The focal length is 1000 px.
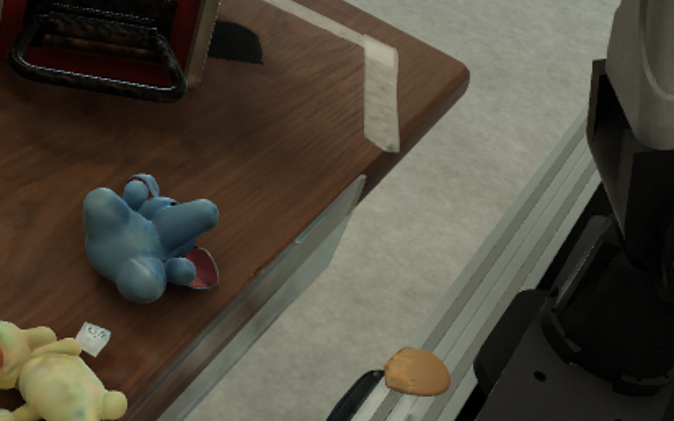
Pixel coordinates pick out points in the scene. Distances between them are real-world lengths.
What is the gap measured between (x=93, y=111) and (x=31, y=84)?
0.135 ft

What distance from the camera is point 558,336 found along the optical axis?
47.6cm

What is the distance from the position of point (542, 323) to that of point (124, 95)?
0.251 metres

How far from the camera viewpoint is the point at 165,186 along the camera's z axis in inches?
21.55

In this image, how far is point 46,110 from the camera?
0.567 metres

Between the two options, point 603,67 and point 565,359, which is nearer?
point 603,67

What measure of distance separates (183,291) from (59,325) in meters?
0.066

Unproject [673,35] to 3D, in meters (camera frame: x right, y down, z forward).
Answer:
(0.117, -0.061, 0.360)

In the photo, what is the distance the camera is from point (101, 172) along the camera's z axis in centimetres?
54.0

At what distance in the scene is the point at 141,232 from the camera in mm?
465

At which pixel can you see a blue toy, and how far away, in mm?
(123,240), 460 mm

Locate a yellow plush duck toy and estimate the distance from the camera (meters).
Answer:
(22,367), 0.405 meters

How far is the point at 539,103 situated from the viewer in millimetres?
2157

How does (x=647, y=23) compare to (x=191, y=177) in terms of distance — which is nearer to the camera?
(x=647, y=23)

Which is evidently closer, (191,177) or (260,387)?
(191,177)

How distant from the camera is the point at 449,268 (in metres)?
1.641

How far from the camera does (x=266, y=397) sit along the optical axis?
1.317 metres

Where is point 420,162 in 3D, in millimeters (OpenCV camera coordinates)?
(151, -88, 1851)

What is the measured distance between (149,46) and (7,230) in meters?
0.154
